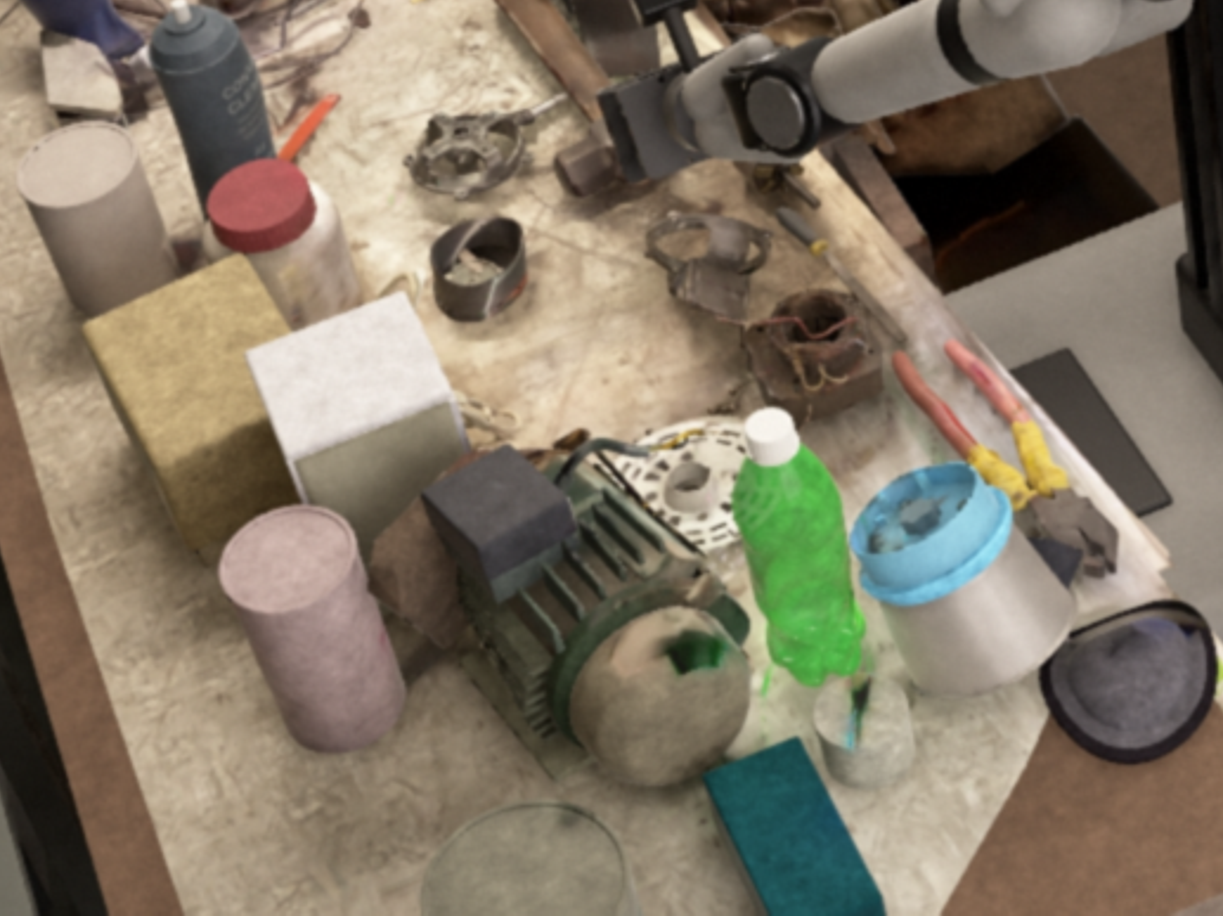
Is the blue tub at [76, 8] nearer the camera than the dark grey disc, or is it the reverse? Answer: Looks like the dark grey disc.
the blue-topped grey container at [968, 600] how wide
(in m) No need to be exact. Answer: Best guess: 0.1 meters.
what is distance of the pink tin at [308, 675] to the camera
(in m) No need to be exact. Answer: The depth is 2.2 meters.
